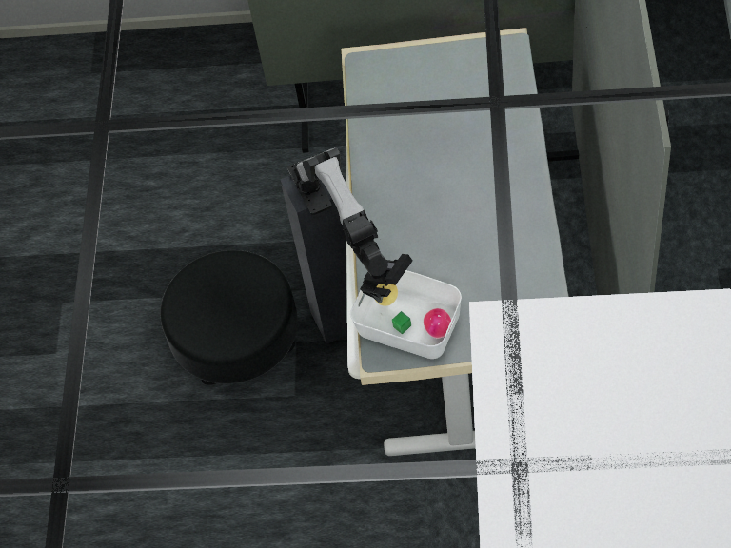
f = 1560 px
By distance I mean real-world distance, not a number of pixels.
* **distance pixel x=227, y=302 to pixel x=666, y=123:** 7 ft
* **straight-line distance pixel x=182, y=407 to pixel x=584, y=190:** 5 ft
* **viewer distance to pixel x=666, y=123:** 11 ft
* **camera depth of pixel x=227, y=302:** 17 ft
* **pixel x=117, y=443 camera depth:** 17 ft
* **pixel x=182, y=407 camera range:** 17 ft
